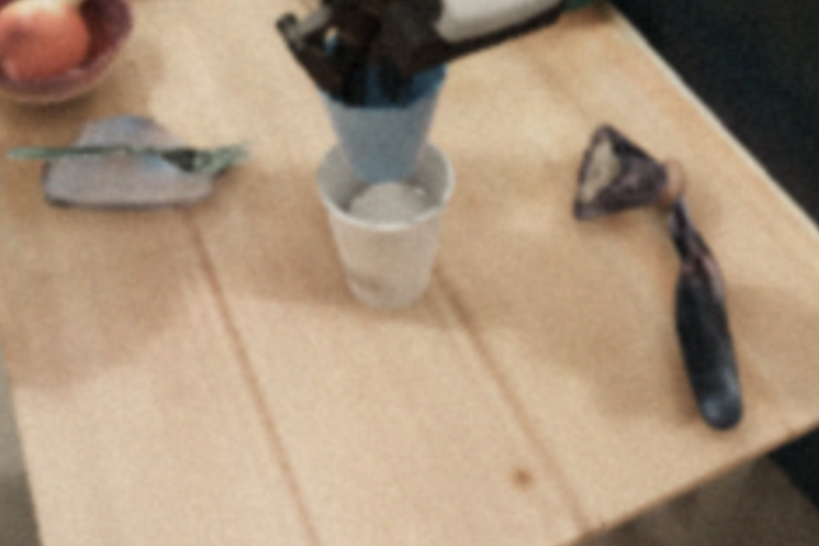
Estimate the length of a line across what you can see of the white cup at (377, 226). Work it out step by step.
Real span ≈ 7.1 cm
Endpoints: (332, 228), (440, 224)
Span in pixels = √((440 − 332)² + (228 − 224)²) = 108 px
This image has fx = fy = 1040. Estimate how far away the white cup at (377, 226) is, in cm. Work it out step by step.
Depth = focal length × real span ÷ span in pixels = 1040 × 7.1 ÷ 108 = 68.4 cm
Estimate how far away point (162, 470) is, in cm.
65.5
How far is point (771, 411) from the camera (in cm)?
71.4
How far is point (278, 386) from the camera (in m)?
0.704
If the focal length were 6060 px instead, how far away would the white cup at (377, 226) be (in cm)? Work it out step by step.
Depth = focal length × real span ÷ span in pixels = 6060 × 7.1 ÷ 108 = 398.4 cm
